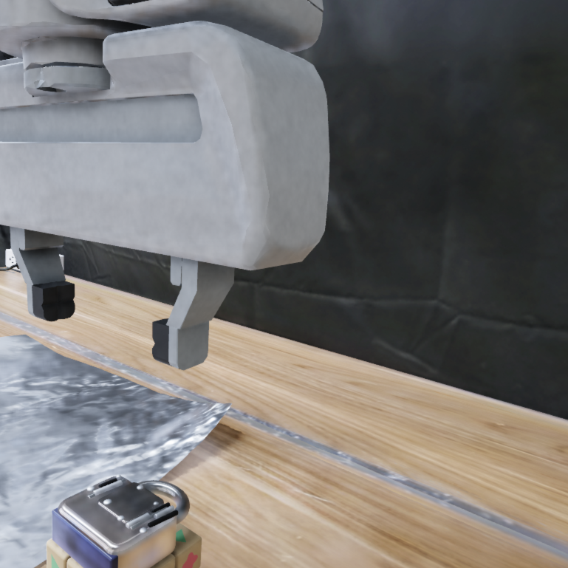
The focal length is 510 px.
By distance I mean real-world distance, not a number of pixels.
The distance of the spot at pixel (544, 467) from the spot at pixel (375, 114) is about 47.1 cm.
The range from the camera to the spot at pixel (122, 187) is 18.5 cm.
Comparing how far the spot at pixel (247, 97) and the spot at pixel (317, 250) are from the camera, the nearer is the spot at pixel (247, 97).
